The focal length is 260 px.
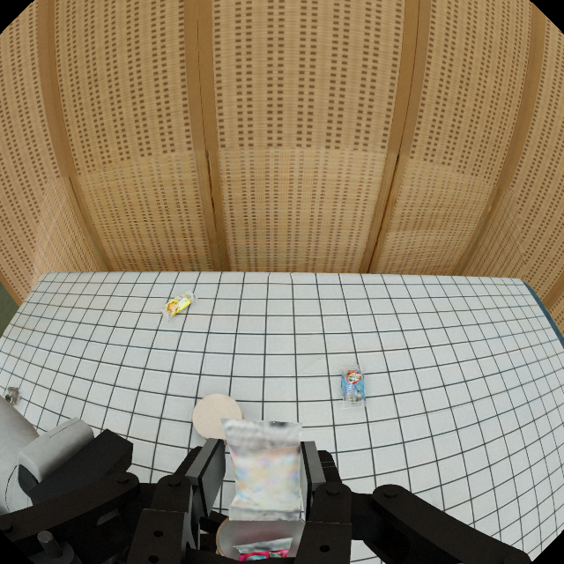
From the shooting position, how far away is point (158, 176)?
2.078 ft

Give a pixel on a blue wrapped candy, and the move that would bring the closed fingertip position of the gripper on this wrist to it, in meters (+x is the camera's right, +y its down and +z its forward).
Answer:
(349, 377), offset (0.107, 0.052, 0.245)

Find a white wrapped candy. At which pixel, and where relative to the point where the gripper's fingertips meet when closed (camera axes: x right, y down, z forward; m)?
(258, 460), offset (-0.001, -0.002, -0.001)

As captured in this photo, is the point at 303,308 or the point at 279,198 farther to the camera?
the point at 279,198

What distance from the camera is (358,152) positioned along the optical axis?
0.581 metres

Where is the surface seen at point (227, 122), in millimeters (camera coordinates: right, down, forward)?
(-132, -390, 539)

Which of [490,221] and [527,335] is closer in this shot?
[527,335]

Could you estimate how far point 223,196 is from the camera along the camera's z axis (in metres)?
0.684

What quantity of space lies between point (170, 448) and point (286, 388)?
183 millimetres

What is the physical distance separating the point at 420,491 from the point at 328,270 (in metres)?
0.713

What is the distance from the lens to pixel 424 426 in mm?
289

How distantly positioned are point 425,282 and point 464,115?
50.5 cm

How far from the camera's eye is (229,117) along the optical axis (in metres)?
0.531

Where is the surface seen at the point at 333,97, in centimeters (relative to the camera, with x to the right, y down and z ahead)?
(12.0, -43.0, 48.8)

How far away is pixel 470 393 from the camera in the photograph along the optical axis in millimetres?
315

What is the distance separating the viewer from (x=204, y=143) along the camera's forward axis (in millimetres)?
572

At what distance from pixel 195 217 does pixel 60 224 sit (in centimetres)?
53.4

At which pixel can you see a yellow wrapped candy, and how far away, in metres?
(173, 308), 0.435 metres

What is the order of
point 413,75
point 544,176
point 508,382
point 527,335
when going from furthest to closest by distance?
point 544,176 > point 413,75 > point 527,335 > point 508,382

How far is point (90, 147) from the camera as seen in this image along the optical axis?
0.547m
